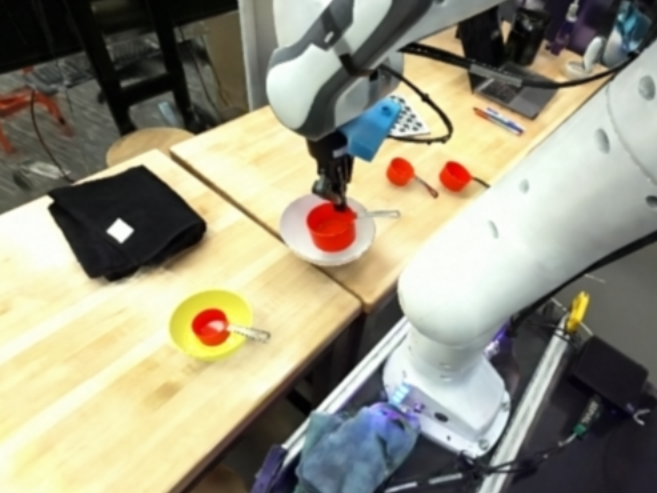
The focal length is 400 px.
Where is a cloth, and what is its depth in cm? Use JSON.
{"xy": [321, 488], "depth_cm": 51.6}
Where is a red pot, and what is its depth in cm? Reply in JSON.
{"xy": [324, 236], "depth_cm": 69.6}
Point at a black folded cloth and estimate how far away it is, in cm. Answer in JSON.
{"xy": [133, 224], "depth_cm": 69.6}
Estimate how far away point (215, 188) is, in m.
0.866
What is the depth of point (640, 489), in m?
0.664
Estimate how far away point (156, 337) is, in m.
0.633
